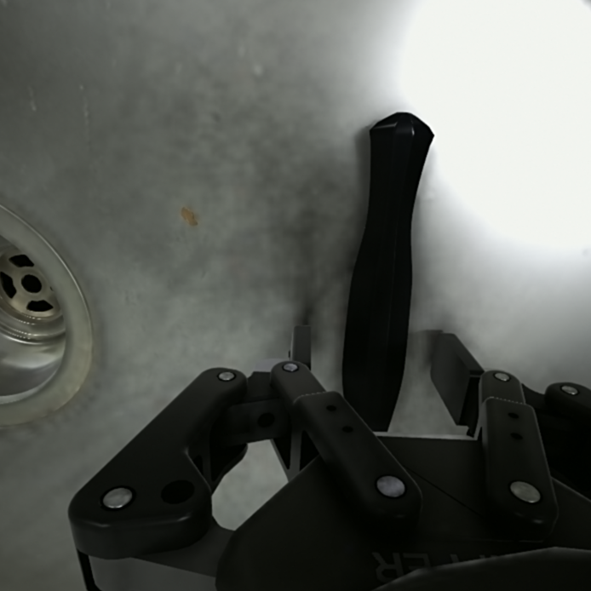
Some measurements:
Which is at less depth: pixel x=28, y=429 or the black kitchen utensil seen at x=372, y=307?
the black kitchen utensil seen at x=372, y=307
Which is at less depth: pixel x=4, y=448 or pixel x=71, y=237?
pixel x=71, y=237
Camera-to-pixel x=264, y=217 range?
6.3 in
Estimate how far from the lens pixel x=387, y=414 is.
6.4 in
